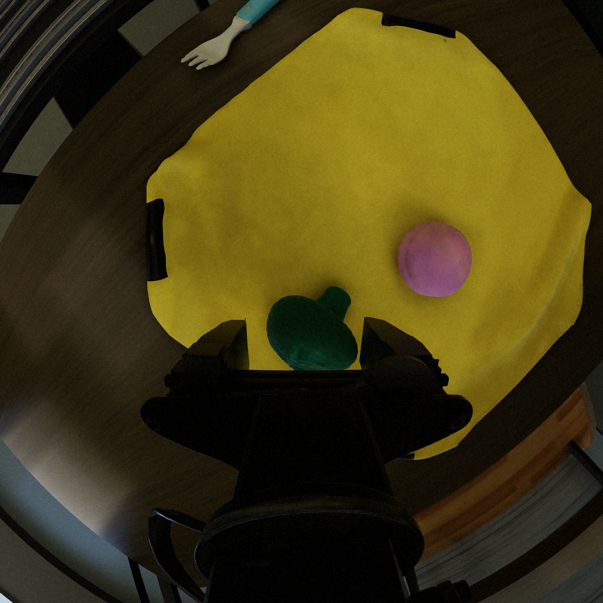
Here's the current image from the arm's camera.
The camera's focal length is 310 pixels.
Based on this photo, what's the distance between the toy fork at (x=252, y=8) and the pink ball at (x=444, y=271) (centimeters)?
approximately 20.0cm
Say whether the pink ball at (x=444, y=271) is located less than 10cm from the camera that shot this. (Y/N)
N
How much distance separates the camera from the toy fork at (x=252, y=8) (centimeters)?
approximately 13.1cm
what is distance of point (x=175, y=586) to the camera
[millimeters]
approximately 282mm
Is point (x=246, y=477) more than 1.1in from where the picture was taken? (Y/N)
Y
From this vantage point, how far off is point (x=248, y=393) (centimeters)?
approximately 8.1cm
